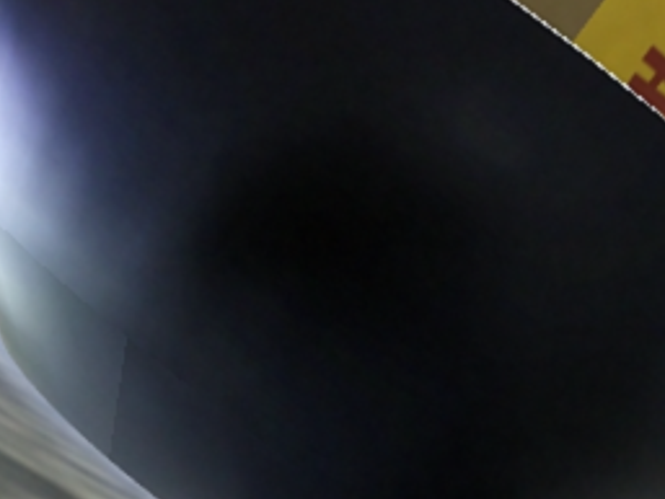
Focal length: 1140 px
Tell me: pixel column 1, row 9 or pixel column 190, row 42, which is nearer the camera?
pixel column 190, row 42

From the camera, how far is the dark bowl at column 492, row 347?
15.6 cm

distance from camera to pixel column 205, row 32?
15.7 cm

